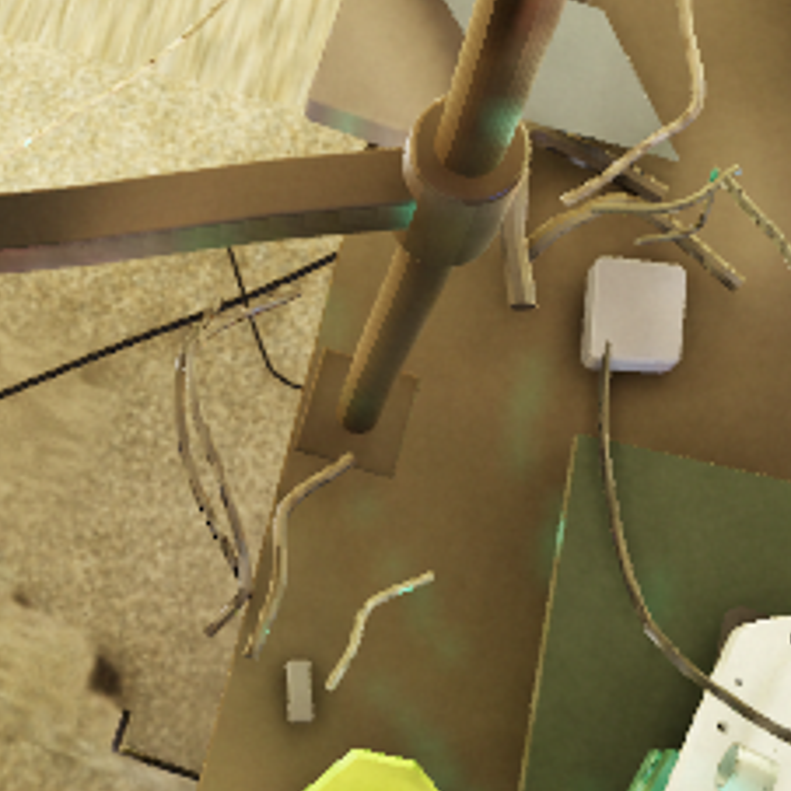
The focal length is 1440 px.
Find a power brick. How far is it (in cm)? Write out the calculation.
Pixel: (652, 316)
Opposite edges: (629, 370), (638, 259)
Apparent span = √((638 − 629)² + (370 − 259)²) = 111 px
True span ≈ 6.0 cm
Distance = focal length × true span / apparent span = 1440 × 6.0 / 111 = 77.8 cm
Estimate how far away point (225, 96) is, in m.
1.651
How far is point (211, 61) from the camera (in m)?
1.666
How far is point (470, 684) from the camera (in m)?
0.718
